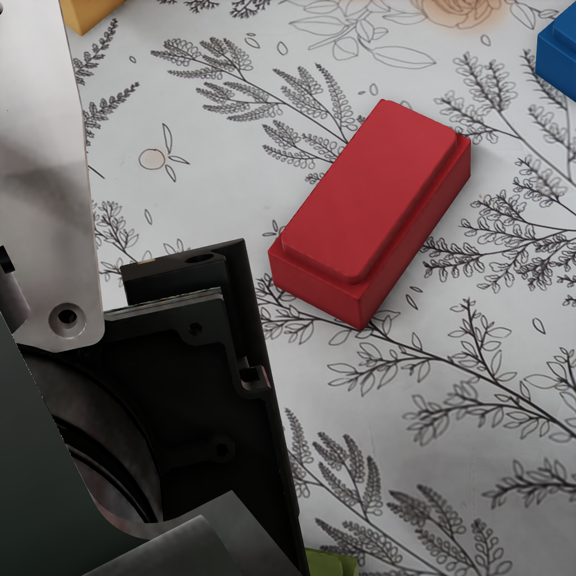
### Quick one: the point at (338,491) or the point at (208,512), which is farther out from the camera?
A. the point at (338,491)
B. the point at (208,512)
A.

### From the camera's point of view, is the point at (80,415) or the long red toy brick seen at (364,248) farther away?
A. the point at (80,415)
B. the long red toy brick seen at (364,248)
B.

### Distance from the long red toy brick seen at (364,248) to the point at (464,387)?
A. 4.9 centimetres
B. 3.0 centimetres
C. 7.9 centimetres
A.

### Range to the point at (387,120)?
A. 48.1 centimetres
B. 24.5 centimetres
A.

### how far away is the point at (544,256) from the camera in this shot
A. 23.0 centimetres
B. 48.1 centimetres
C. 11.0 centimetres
B.

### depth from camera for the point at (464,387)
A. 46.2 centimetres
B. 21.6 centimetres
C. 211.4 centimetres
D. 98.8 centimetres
A.

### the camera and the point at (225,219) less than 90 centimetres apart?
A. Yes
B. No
A.

